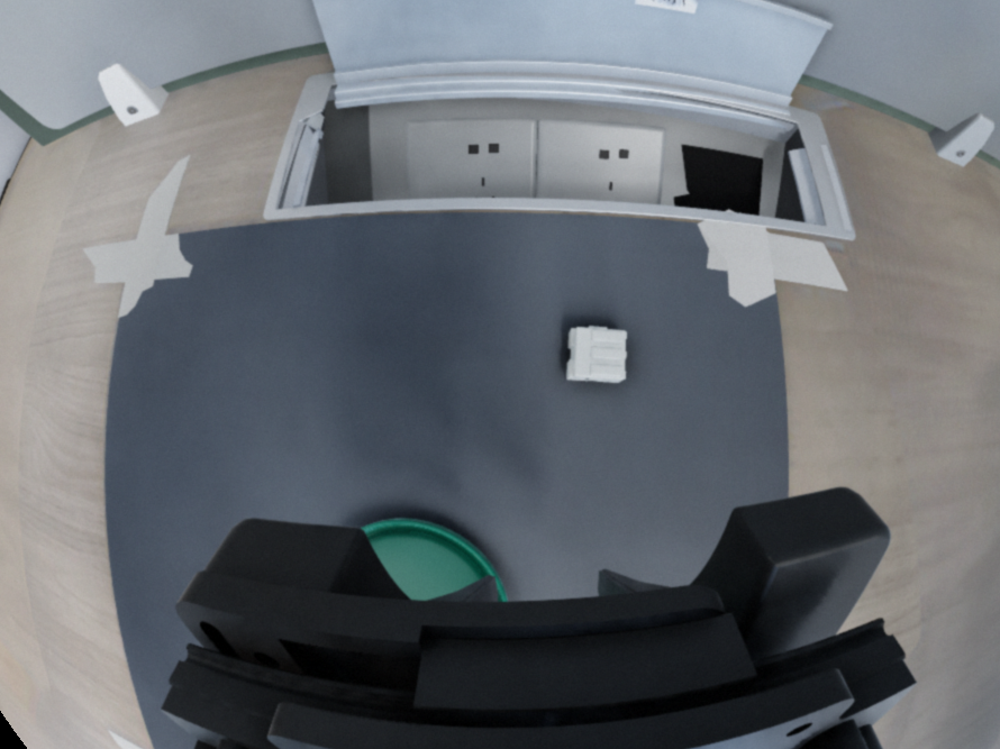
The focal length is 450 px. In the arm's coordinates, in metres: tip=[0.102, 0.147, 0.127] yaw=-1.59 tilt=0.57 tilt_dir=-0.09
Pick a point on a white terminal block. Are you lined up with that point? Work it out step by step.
White terminal block: pixel (599, 349)
Going straight down, the gripper lands at: (541, 552)
Error right in the image ≈ 0.029 m
Error up in the image ≈ 0.090 m
Image right, in the arm's axes = (cos(yaw), sin(yaw)) = (cos(-1.59), sin(-1.59)) = (-0.019, -1.000)
Image up, in the arm's axes = (-sin(yaw), cos(yaw)) = (1.000, -0.019)
Move = error right · image right + error up · image up = 0.029 · (-0.019, -1.000) + 0.090 · (1.000, -0.019) = (0.089, -0.031) m
New position = tip + move = (0.102, 0.147) + (0.089, -0.031) = (0.191, 0.116) m
Length of the move = √(0.089² + (-0.031)²) = 0.094 m
Lined up (within 0.02 m)? 0.094 ≥ 0.02, so no
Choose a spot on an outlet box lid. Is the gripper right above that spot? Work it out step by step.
Outlet box lid: pixel (626, 3)
Going straight down, the gripper lands at: (541, 552)
Error right in the image ≈ 0.060 m
Error up in the image ≈ 0.277 m
Image right, in the arm's axes = (cos(yaw), sin(yaw)) = (cos(-1.59), sin(-1.59)) = (-0.019, -1.000)
Image up, in the arm's axes = (-sin(yaw), cos(yaw)) = (1.000, -0.019)
Move = error right · image right + error up · image up = 0.060 · (-0.019, -1.000) + 0.277 · (1.000, -0.019) = (0.276, -0.065) m
New position = tip + move = (0.102, 0.147) + (0.276, -0.065) = (0.378, 0.082) m
Length of the move = √(0.276² + (-0.065)²) = 0.284 m
Lined up (within 0.02 m)? 0.284 ≥ 0.02, so no
